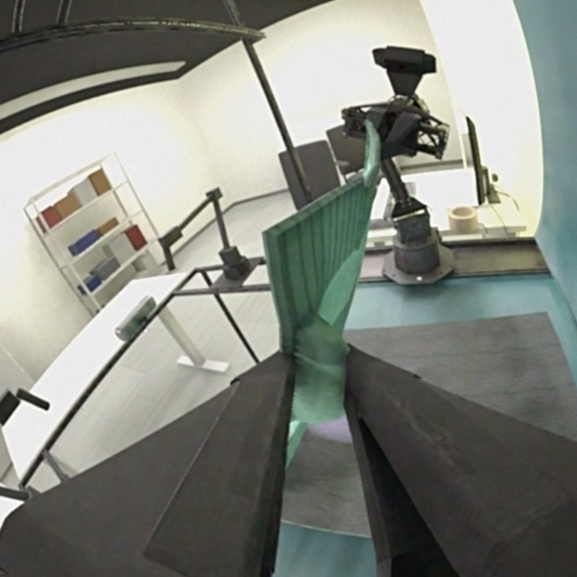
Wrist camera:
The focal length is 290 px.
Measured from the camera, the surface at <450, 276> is 682 mm away.
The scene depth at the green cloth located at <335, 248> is 101 mm.
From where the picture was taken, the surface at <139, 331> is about 1062 mm away.
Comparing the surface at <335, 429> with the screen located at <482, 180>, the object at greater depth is the screen located at <482, 180>.
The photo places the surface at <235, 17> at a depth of 581 mm.
